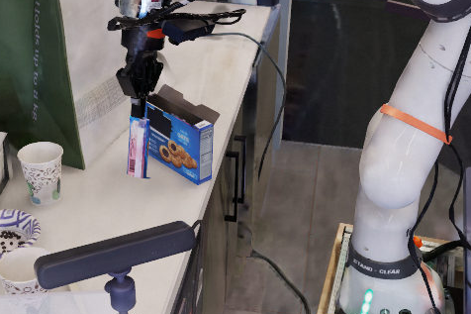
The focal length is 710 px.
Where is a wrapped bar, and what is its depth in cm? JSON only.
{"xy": [139, 157], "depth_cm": 126.7}
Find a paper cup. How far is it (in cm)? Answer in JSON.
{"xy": [32, 157], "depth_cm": 147.2}
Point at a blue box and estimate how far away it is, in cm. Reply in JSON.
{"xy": [171, 141], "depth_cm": 158.7}
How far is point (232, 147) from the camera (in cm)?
209.3
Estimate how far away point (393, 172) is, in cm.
108.5
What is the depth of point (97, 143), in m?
1.640
